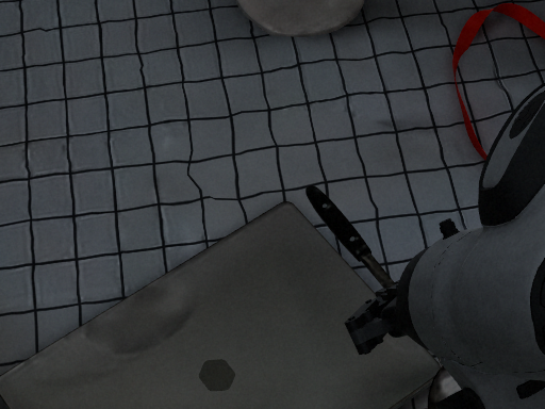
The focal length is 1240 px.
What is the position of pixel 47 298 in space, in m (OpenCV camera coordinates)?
(-0.194, 0.081, 1.070)

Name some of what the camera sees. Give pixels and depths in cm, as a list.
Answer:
- silver ladle (330, 212): 100.5 cm
- red lanyard (519, 12): 123.1 cm

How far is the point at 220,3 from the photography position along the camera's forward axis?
4.151 feet

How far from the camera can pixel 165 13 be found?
49.60 inches

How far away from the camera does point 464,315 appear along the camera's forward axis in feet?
2.211

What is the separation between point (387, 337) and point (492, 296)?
0.388 m

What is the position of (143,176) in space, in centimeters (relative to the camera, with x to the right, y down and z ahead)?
(-11.9, -2.6, 114.2)

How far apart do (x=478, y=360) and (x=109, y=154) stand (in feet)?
1.748

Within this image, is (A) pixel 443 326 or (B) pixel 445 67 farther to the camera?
(B) pixel 445 67

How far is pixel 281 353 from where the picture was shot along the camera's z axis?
101.6 centimetres

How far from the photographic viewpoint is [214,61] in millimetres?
1218

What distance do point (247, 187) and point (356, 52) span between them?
193 mm

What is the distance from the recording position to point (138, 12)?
4.141 ft

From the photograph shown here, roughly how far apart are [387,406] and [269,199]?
0.234m

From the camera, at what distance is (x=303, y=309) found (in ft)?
3.410

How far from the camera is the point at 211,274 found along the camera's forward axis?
3.485 feet

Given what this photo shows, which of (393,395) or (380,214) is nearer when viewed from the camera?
(393,395)

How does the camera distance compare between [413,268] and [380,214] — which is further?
[380,214]
